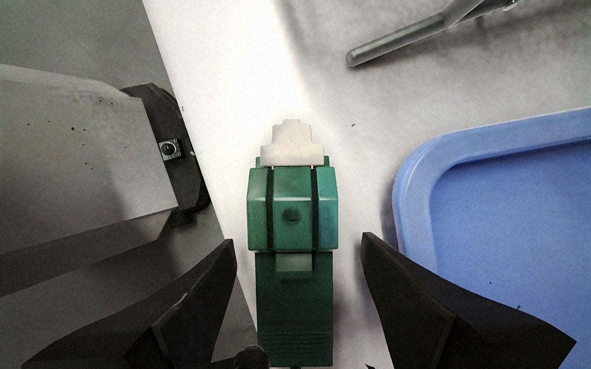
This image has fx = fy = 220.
- more distant: the point at (x=304, y=279) or the point at (x=53, y=323): The point at (x=53, y=323).
- the point at (x=276, y=186) distance to camera: 101 millimetres.
- the grey mesh rack @ (x=422, y=29) camera distance: 125 millimetres.
- estimated depth of the point at (x=49, y=116): 571 millimetres.
- the point at (x=125, y=60) distance to camera: 879 millimetres.
- range to the point at (x=114, y=270): 910 millimetres.
- spatial distance the grey mesh rack @ (x=422, y=29) to the point at (x=114, y=270): 1228 millimetres.
